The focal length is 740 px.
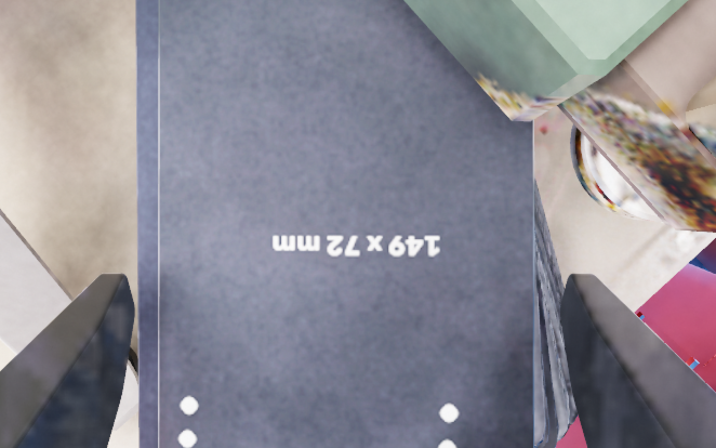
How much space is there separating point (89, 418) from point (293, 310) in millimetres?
41

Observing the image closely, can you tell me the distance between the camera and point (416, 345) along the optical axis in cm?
13.8

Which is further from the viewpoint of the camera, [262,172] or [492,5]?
[262,172]

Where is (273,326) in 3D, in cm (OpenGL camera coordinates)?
(-1.6, -1.9, -13.9)

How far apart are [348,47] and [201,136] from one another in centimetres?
3.2

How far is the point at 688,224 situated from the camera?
0.376ft

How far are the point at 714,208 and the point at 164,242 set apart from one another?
0.093 metres

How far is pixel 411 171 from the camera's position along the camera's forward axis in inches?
5.41

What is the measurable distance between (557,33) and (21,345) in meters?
0.200

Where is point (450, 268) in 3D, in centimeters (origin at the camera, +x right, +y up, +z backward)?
(1.7, -0.8, -13.7)

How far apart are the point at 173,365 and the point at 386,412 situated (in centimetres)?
4.1

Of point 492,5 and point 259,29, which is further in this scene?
point 259,29

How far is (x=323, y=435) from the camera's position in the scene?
0.456 ft

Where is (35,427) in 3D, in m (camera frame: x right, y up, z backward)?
(-0.043, -0.027, -0.098)

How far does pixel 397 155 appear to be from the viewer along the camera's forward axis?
0.451ft

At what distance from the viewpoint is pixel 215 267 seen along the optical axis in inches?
5.50

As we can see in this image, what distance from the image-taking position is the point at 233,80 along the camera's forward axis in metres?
0.139

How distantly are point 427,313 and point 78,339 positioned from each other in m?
0.061

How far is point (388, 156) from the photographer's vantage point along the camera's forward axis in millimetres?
138

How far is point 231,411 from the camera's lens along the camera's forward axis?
14.0 centimetres

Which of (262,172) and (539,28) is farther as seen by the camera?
(262,172)
